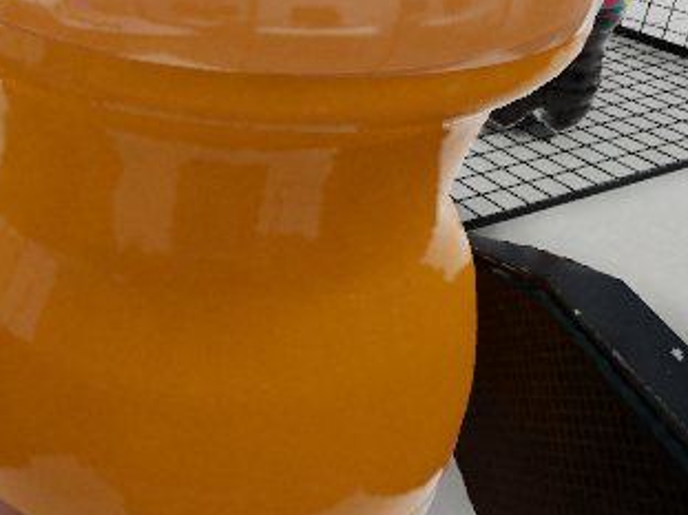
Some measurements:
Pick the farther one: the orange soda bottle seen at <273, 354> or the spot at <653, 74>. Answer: the spot at <653, 74>
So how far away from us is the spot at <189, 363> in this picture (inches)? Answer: 2.4 in
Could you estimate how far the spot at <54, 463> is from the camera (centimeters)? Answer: 6.3 cm
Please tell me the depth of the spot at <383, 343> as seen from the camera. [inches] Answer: 2.7 in
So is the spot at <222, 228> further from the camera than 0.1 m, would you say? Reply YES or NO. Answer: NO
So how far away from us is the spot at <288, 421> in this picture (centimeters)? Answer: 6.5 cm
